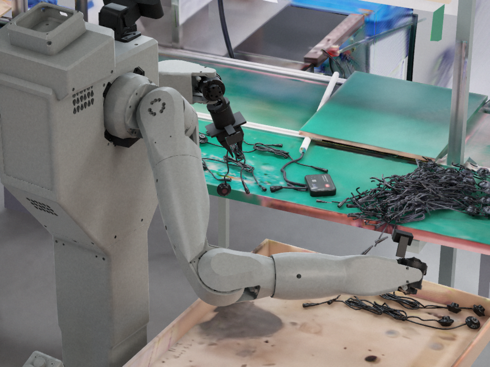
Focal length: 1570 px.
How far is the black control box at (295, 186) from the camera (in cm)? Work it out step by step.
Actual size ≈ 18.2 cm
Edges: (269, 188), (334, 184)
Size in pixels = √((334 - 269)² + (188 - 184)²) = 65 px
Depth = focal length · actual size / size in pixels = 1570 · 18.2 / 65 = 439.6 cm
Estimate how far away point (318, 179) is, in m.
4.452
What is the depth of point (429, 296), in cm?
414.5
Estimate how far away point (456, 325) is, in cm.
403.2
